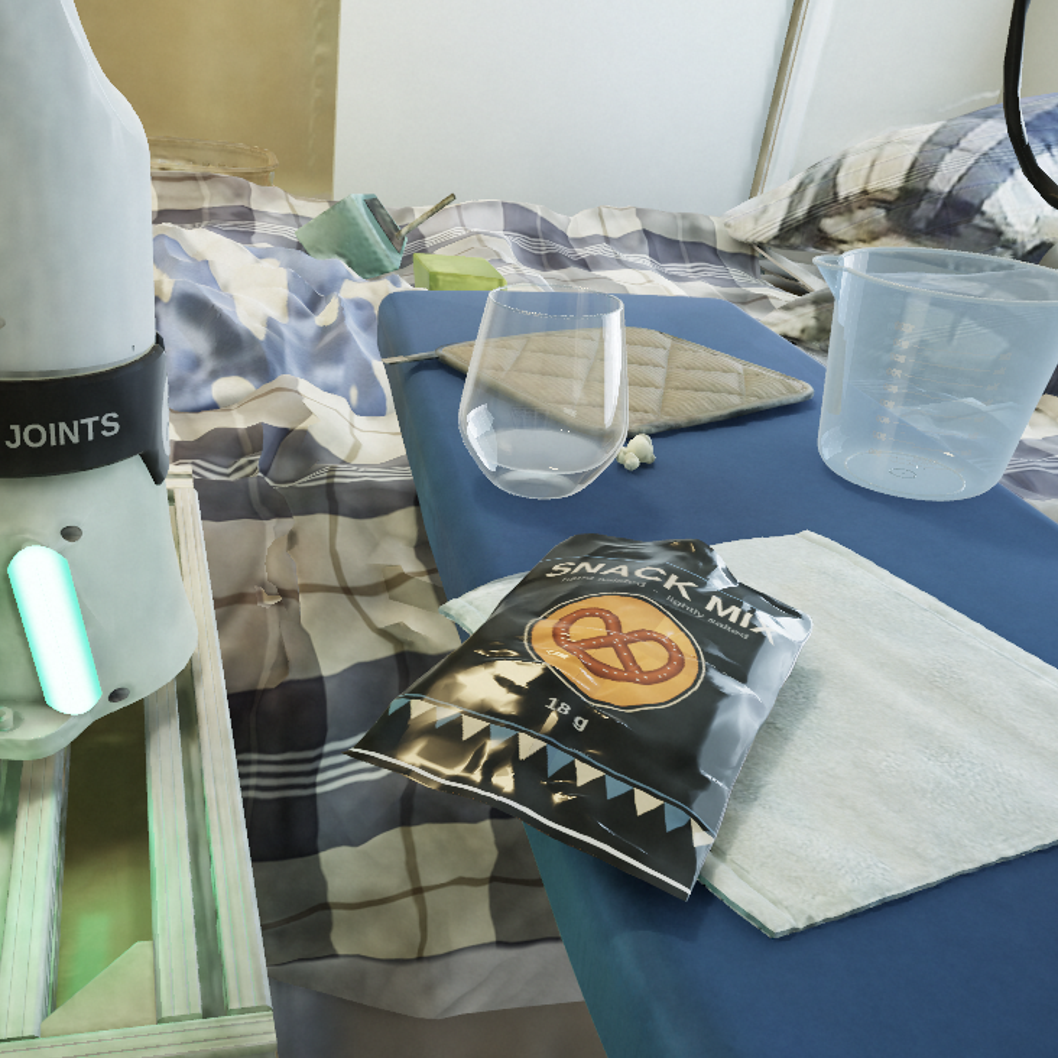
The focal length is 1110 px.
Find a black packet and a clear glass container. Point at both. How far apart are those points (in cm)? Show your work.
Black packet: pixel (599, 674), depth ~ 39.4 cm
Clear glass container: pixel (555, 418), depth ~ 56.8 cm
Gap in the image plane ~ 13.2 cm
Depth gap = 56.8 - 39.4 = 17.4 cm
Distance = sqrt(gap in the image plane**2 + depth gap**2) = sqrt(13.2**2 + 17.4**2) = 21.8 cm
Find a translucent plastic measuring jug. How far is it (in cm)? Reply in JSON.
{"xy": [901, 369], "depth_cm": 59.3}
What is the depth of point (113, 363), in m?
0.42
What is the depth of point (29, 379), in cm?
40.0
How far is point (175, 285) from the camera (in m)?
1.30
